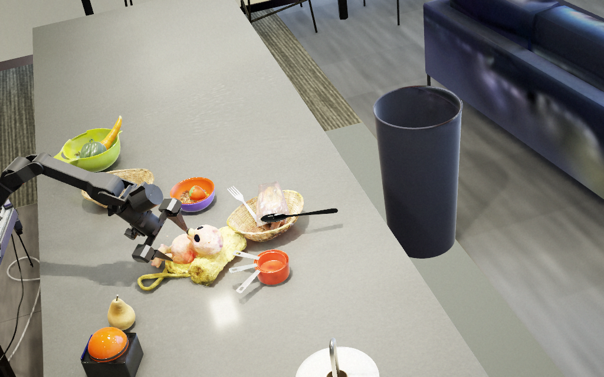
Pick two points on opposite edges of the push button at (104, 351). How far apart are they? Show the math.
Real span ≈ 13.9 cm
Endpoints: (83, 351), (143, 351)
Span in the image = 143 - 83 = 60 px
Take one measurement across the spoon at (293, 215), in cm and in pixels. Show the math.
Real span ≈ 20.5 cm
Endpoints: (260, 219), (334, 212)
Span in the image = sqrt((334 - 260)^2 + (219 - 212)^2) = 74 px
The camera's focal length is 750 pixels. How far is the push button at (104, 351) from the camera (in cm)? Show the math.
Depth = focal length * real span / span in the image = 750 * 13.9 / 60 = 173.8 cm
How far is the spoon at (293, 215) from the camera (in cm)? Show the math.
Depth = focal length * real span / span in the image = 750 * 20.5 / 74 = 207.8 cm
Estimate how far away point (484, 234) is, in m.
3.411
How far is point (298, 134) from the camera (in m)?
2.552
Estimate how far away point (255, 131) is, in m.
2.606
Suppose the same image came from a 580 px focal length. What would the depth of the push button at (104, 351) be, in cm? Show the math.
Depth = focal length * real span / span in the image = 580 * 13.9 / 60 = 134.4 cm
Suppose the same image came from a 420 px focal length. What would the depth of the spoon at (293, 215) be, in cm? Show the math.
Depth = focal length * real span / span in the image = 420 * 20.5 / 74 = 116.4 cm
